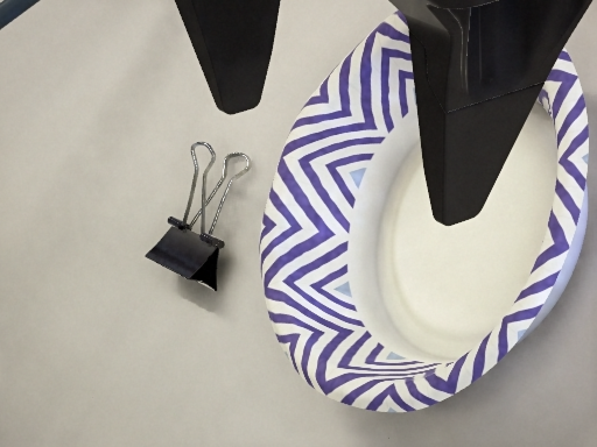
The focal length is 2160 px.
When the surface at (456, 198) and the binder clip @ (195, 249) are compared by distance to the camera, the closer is the surface at (456, 198).
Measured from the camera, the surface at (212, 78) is 55 centimetres away.
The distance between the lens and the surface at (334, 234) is 80 centimetres.
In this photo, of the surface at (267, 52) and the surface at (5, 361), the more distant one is the surface at (5, 361).
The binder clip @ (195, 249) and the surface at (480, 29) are 41 centimetres apart.
